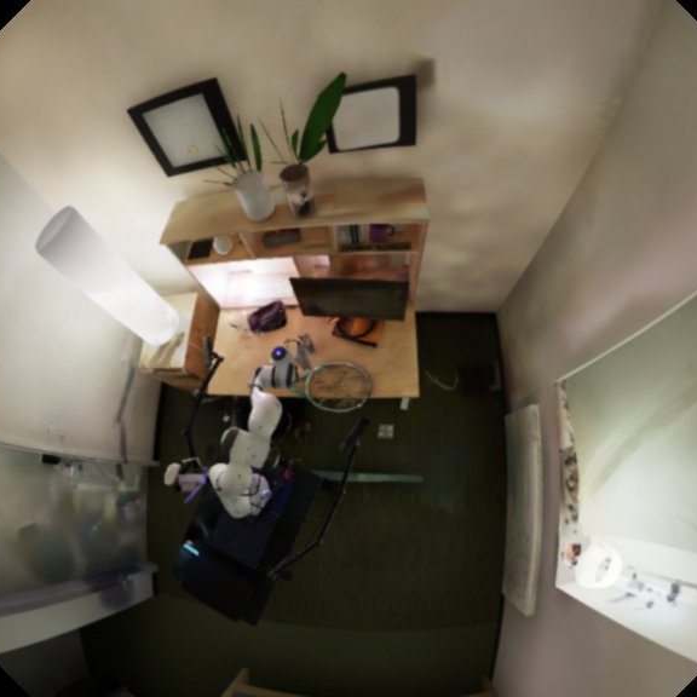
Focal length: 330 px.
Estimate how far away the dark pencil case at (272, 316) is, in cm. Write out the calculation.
Real size: about 23.4 cm
Opposite edges: (249, 326), (285, 311)
Apparent size = sqrt((285 - 249)^2 + (326 - 311)^2) = 39 px
Distance from the camera = focal length * real size / apparent size = 330 * 23.4 / 39 = 198.0 cm
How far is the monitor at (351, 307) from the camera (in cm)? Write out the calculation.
Real size: about 53.2 cm
Opposite edges: (300, 306), (405, 310)
Apparent size = sqrt((405 - 300)^2 + (310 - 306)^2) = 105 px
Distance from the camera = focal length * real size / apparent size = 330 * 53.2 / 105 = 167.2 cm
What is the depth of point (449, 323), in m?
2.658
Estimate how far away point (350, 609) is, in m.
1.934
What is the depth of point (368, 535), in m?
2.140
